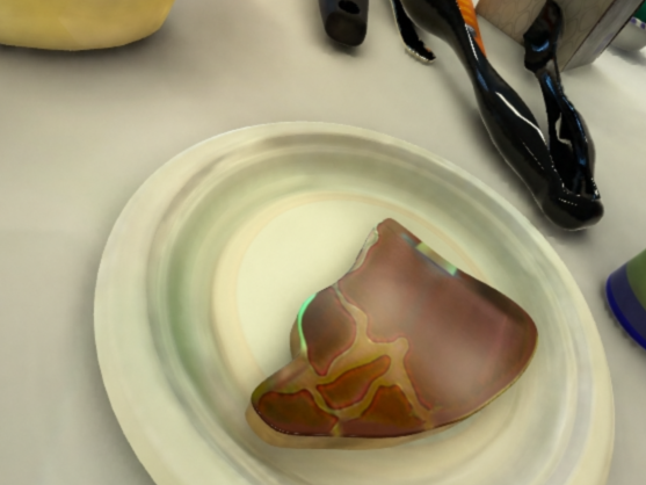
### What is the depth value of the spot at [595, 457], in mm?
About 90 millimetres from the camera.

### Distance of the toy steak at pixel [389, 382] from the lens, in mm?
Approximately 92 millimetres.

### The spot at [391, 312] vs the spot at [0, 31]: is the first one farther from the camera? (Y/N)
N

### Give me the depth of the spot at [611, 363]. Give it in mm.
About 138 millimetres.

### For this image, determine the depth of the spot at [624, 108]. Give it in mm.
The depth is 360 millimetres.

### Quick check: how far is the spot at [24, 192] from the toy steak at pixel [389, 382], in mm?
~113 millimetres

